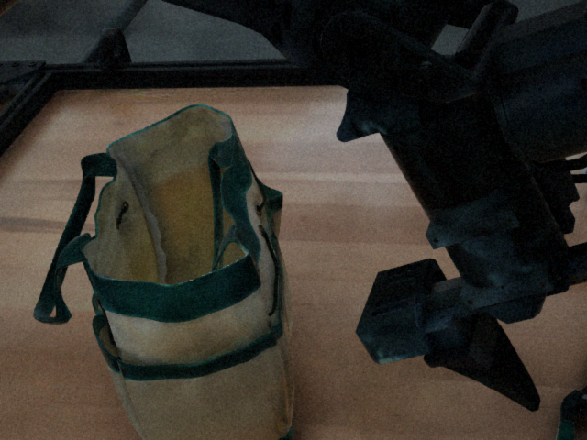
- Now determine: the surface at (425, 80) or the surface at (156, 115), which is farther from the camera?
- The surface at (156, 115)
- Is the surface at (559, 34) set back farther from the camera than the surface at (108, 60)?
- No
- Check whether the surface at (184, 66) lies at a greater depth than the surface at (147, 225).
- Yes
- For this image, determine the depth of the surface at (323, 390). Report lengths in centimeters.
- 73.7 centimeters
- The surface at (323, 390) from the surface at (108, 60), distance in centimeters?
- 50.9 centimeters
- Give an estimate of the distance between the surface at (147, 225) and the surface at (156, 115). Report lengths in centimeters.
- 31.9 centimeters
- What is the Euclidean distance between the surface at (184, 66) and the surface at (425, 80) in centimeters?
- 63.3 centimeters
